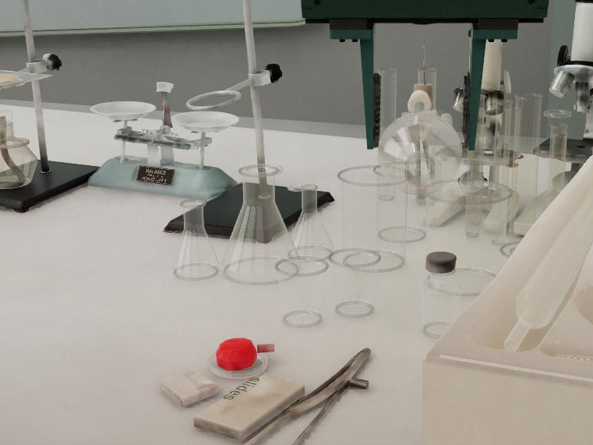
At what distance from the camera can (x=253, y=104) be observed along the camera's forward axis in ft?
4.218

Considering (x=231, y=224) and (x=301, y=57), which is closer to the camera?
(x=231, y=224)

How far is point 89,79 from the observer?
8.411 feet

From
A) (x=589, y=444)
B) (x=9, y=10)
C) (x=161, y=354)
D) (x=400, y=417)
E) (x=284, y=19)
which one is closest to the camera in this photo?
(x=589, y=444)

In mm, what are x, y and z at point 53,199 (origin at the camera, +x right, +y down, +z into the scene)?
(-313, -30, 1386)

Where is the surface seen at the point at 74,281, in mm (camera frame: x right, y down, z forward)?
(-225, 60, 1093)

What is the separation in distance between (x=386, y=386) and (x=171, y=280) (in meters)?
0.318

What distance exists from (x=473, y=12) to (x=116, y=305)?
51.2 cm

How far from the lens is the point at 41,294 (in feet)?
3.480

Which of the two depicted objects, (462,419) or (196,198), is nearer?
(462,419)

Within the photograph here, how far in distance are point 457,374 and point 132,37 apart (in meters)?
2.145

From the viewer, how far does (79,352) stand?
926mm

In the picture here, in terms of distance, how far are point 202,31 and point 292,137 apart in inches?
38.38

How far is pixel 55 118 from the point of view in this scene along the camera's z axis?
1.871 meters

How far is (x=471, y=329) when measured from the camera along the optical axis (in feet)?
1.857

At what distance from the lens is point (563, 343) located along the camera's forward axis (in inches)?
21.71

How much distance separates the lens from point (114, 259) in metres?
1.155

